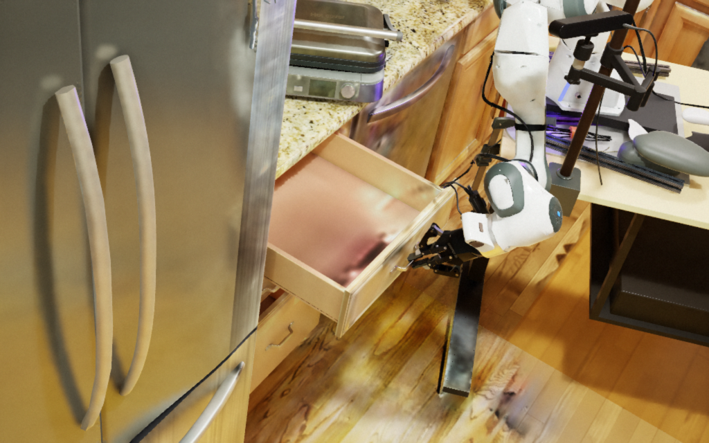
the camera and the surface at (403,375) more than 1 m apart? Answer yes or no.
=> yes
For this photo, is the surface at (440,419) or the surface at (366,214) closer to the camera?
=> surface at (366,214)
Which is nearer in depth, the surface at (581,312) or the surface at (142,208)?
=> surface at (142,208)
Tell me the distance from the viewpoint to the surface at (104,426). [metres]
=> 1.66
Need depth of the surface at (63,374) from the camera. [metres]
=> 1.44
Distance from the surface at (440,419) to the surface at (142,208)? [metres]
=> 1.65
